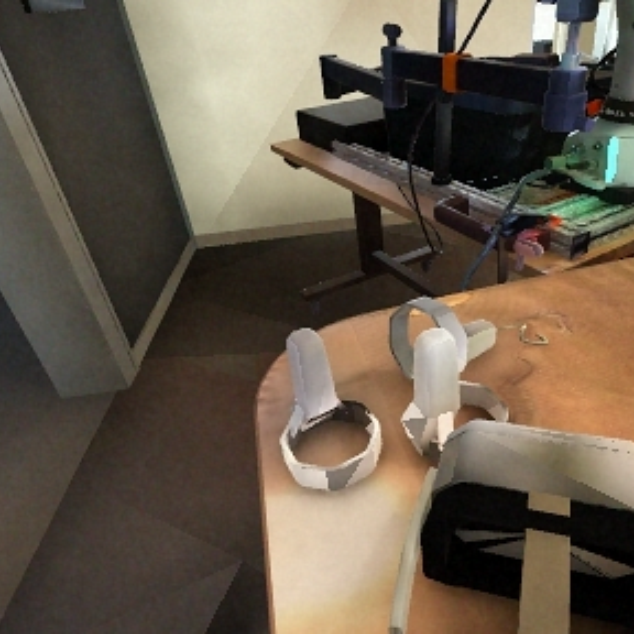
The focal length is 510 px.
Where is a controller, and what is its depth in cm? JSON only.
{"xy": [309, 344], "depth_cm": 43.0}
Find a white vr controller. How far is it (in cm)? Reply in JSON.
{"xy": [428, 436], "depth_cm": 45.3}
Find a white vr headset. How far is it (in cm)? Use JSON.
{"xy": [621, 540], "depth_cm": 30.0}
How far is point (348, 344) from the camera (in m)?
0.641
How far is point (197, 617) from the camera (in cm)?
115.1
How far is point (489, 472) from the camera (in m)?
0.350
